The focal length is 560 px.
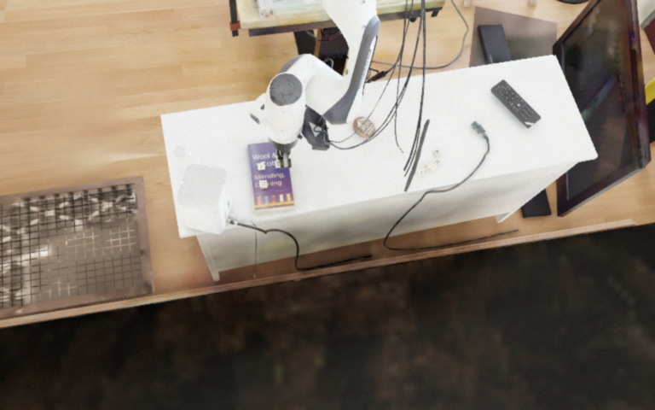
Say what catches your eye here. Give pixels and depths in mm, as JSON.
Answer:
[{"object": "black remote control", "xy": [524, 108], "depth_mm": 1642}, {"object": "black power cable", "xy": [474, 125], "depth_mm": 1619}, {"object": "white router", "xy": [212, 204], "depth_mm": 1252}, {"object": "purple paperback book", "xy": [275, 201], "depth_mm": 1465}]

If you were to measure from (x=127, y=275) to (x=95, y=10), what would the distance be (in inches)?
45.53

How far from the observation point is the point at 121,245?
203.2 cm

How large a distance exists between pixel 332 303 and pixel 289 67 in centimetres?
107.2

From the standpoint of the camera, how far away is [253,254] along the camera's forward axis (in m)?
1.81

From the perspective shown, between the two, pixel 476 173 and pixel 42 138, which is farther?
pixel 42 138

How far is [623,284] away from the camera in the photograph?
7.185 feet

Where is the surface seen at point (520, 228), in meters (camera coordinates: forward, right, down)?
(2.224, 0.768, 0.093)

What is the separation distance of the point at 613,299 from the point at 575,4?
139.6 cm

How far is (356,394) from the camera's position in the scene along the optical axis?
76.62 inches

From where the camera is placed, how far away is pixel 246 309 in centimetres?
200.4

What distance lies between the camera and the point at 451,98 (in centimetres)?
166.4

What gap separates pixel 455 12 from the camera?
8.378 feet

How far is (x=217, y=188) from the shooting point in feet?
4.16

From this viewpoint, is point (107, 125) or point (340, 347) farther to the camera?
point (107, 125)

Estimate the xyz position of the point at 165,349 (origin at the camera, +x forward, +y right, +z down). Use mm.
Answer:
(1929, -560, 498)

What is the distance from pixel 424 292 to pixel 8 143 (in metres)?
1.67

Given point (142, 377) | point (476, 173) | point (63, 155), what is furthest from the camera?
point (63, 155)
